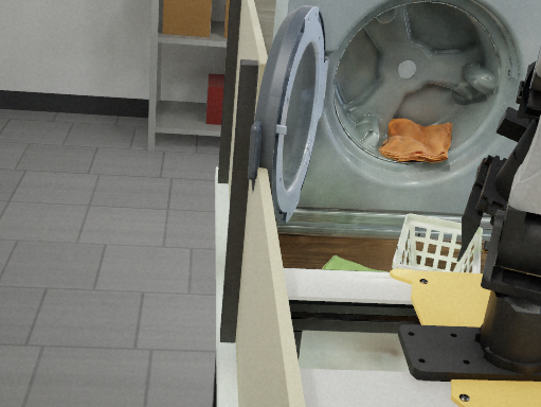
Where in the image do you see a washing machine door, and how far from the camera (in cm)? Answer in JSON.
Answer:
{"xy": [287, 133], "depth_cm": 84.9}

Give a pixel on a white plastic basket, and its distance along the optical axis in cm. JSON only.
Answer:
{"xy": [450, 227], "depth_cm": 102.7}

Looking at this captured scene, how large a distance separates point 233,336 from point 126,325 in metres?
1.424

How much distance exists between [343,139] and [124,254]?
1.782 metres

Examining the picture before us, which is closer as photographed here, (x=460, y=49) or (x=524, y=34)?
(x=524, y=34)

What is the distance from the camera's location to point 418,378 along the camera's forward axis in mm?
673

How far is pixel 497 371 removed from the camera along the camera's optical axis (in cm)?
67.8

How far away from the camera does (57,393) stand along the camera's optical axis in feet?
6.723

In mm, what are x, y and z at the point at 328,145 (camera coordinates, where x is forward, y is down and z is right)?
(1048, -77, 78)

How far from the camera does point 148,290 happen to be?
8.314ft

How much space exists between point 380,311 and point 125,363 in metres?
1.509

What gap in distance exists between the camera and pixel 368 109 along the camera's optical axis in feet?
3.746

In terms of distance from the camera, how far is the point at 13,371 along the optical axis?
211.4 centimetres

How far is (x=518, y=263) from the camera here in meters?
0.668

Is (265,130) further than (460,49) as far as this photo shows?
No

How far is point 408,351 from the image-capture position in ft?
2.275

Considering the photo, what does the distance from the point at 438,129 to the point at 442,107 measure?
0.146 ft

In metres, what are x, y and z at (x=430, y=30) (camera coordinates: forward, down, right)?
(1.112, -0.247, 0.228)

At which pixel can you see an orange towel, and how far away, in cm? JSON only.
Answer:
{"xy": [402, 141], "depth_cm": 112.2}
